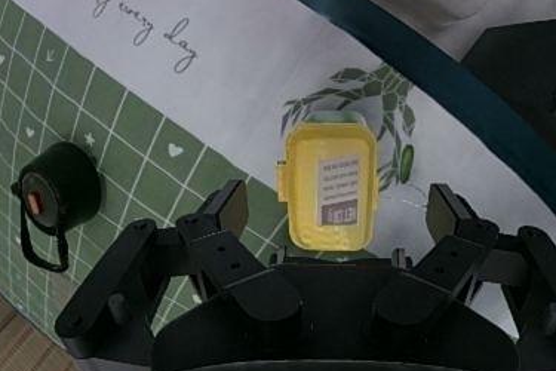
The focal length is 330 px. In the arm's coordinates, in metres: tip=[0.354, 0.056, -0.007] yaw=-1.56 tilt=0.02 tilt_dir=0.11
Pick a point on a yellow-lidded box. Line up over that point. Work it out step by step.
Yellow-lidded box: pixel (320, 207)
Where the gripper would land: (337, 165)
Gap right in the image ≈ -0.010 m
Gap up in the image ≈ -0.028 m
Image right, in the arm's axes = (cos(yaw), sin(yaw)) = (cos(-1.56), sin(-1.56)) = (0.011, -1.000)
Image up, in the arm's axes = (-sin(yaw), cos(yaw)) = (1.000, 0.011)
Move = gap right * image right + gap up * image up = -0.010 * (0.011, -1.000) + (-0.028) * (1.000, 0.011) = (-0.028, 0.010) m
New position = tip + move = (0.354, 0.056) + (-0.028, 0.010) = (0.326, 0.066) m
Length of the move = sqrt((-0.028)^2 + 0.010^2) = 0.030 m
Lined up before moving (within 0.02 m)? 0.030 >= 0.02, so no
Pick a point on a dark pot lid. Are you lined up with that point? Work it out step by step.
Dark pot lid: pixel (34, 201)
Where the gripper would land: (337, 165)
Gap right in the image ≈ -0.281 m
Gap up in the image ≈ -0.037 m
Image right, in the arm's axes = (cos(yaw), sin(yaw)) = (cos(-1.56), sin(-1.56)) = (0.011, -1.000)
Image up, in the arm's axes = (-sin(yaw), cos(yaw)) = (1.000, 0.011)
Move = gap right * image right + gap up * image up = -0.281 * (0.011, -1.000) + (-0.037) * (1.000, 0.011) = (-0.040, 0.281) m
New position = tip + move = (0.354, 0.056) + (-0.040, 0.281) = (0.314, 0.337) m
Length of the move = sqrt((-0.040)^2 + 0.281^2) = 0.284 m
Lined up (within 0.02 m)? 0.284 >= 0.02, so no
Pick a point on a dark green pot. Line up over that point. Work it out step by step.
Dark green pot: pixel (55, 166)
Where the gripper would land: (337, 165)
Gap right in the image ≈ -0.260 m
Gap up in the image ≈ -0.011 m
Image right, in the arm's axes = (cos(yaw), sin(yaw)) = (cos(-1.56), sin(-1.56)) = (0.011, -1.000)
Image up, in the arm's axes = (-sin(yaw), cos(yaw)) = (1.000, 0.011)
Move = gap right * image right + gap up * image up = -0.260 * (0.011, -1.000) + (-0.011) * (1.000, 0.011) = (-0.014, 0.260) m
New position = tip + move = (0.354, 0.056) + (-0.014, 0.260) = (0.340, 0.316) m
Length of the move = sqrt((-0.014)^2 + 0.260^2) = 0.260 m
Lined up before moving (within 0.02 m)? 0.260 >= 0.02, so no
